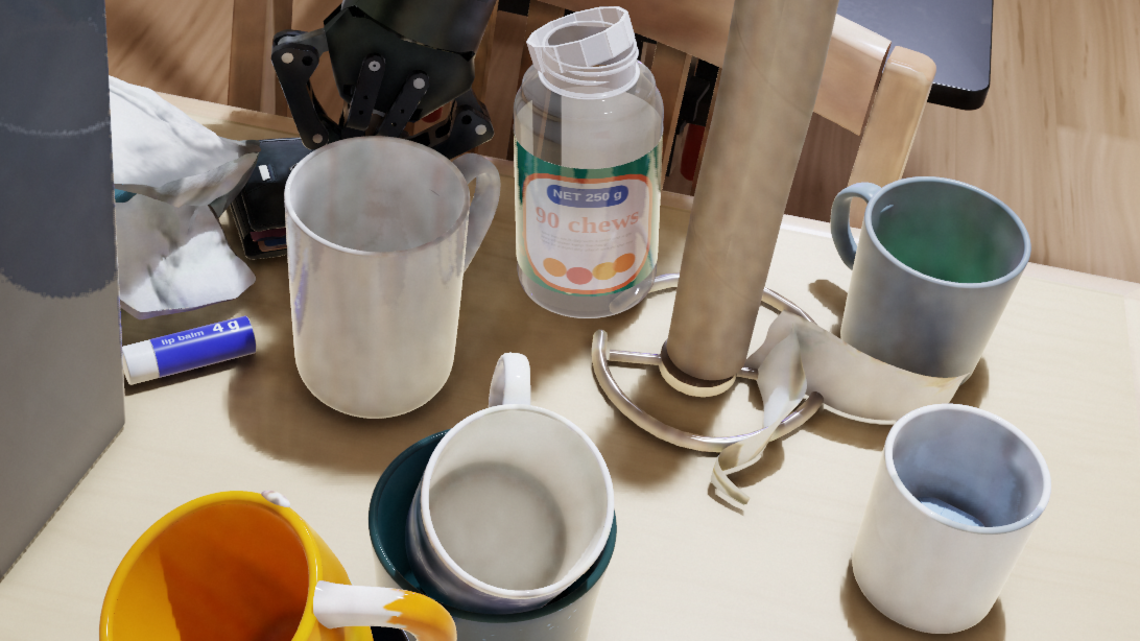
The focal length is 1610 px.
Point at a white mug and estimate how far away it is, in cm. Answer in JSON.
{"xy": [470, 527], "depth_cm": 71.5}
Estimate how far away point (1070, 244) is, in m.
2.21
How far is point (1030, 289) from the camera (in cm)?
96.2
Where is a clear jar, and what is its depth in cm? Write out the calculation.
Position in the image: (591, 86)
Edges: (588, 9), (588, 318)
Span in pixels = 318 - 9 = 309 px
Physical span: about 16.7 cm
Depth = focal length * physical span / span in pixels = 1610 * 16.7 / 309 = 87.0 cm
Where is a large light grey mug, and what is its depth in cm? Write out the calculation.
Position in the image: (383, 306)
Edges: (347, 414), (403, 139)
Span in pixels = sqrt((403 - 347)^2 + (414 - 139)^2) = 281 px
Physical span: about 14.3 cm
Depth = focal length * physical span / span in pixels = 1610 * 14.3 / 281 = 81.9 cm
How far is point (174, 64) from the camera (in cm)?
231.4
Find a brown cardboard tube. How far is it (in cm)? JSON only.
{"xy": [732, 277], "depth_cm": 81.2}
